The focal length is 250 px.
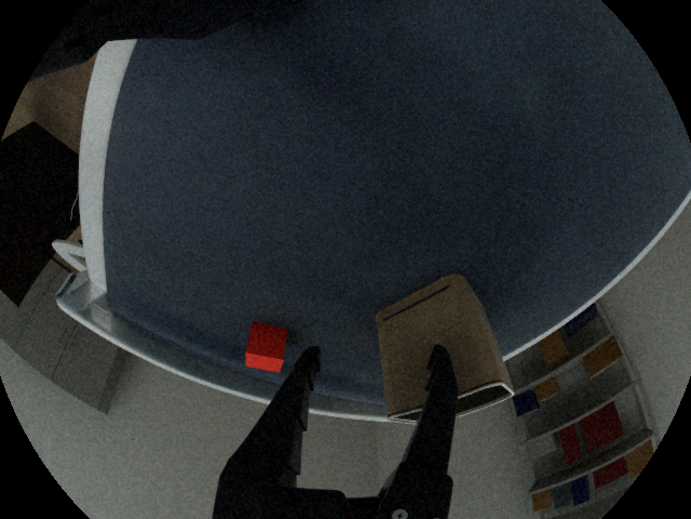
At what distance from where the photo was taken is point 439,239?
138 mm

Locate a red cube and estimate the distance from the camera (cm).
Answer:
(260,343), 18.0 cm

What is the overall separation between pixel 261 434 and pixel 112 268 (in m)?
0.192

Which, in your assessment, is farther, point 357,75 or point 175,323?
point 175,323

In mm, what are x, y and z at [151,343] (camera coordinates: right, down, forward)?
(-205, 88, 199)

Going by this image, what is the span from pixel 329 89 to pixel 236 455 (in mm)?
139

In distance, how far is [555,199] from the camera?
0.383ft

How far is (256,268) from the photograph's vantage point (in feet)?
0.494

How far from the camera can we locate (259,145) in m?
0.099

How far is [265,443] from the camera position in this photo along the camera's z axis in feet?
0.219

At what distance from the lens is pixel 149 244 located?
13.3 cm

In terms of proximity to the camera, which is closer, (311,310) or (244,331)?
(311,310)

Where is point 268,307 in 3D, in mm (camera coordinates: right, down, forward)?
(-57, 36, 178)

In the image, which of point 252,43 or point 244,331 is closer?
point 252,43

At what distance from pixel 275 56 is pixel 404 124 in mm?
61

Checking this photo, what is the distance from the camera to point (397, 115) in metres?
0.092

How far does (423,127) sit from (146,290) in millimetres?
231

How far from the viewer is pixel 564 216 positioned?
12.5 centimetres
